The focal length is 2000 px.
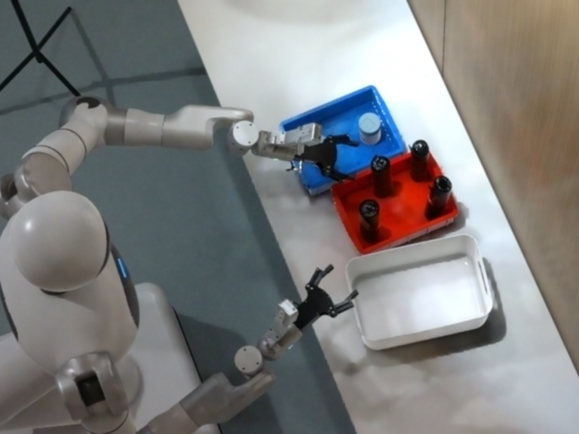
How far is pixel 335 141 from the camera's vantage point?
173.78 inches

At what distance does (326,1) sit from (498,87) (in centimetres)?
78.2

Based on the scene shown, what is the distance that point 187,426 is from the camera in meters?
4.191

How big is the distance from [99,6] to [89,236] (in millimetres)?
1858

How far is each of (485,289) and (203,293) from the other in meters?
1.024

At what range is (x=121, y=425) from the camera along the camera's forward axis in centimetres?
402.8

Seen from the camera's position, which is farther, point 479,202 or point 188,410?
point 479,202

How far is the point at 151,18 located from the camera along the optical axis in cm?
547.2

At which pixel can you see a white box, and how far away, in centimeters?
[424, 307], 448.3 centimeters

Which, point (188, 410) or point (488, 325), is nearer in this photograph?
point (188, 410)

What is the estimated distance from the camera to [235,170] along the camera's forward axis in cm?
531.3

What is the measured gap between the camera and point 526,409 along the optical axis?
14.432 feet

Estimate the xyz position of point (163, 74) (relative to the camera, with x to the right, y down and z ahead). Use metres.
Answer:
(-0.342, -0.385, 5.415)

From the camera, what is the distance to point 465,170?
15.054 ft

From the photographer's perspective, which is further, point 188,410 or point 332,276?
point 332,276

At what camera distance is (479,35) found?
13.382 ft

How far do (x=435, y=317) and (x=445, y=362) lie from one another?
0.106m

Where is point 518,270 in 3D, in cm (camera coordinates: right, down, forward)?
(51.6, 12.0, 450.4)
